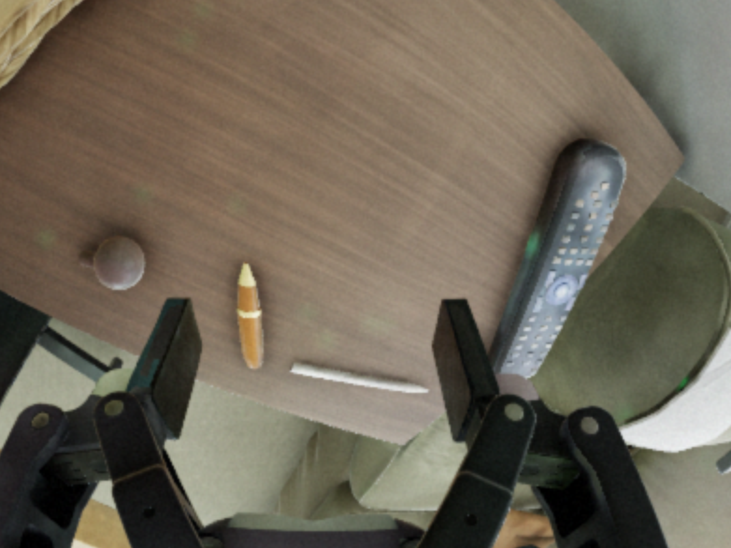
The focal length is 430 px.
[INFO] the wooden pen at [251, 335] distance from the large black remote control at [573, 230] (mm): 241
[INFO] depth at the spot at pixel [159, 100] (mm): 214
[INFO] Euclidean distance the white pen at [412, 389] to the spot at pixel [326, 453] (mm): 885
[INFO] measured depth of the spot at pixel [77, 137] (mm): 217
[INFO] the spot at pixel [541, 118] to the sphere-shaped toy at [122, 272] dist (mm): 283
[INFO] measured depth of the spot at pixel [326, 453] (mm): 1149
[INFO] z offset the spot at pixel [475, 236] from the spot at pixel [470, 382] (mm): 196
[INFO] farther from lens, the white pen at [412, 389] or the sphere-shaped toy at [122, 272]: white pen
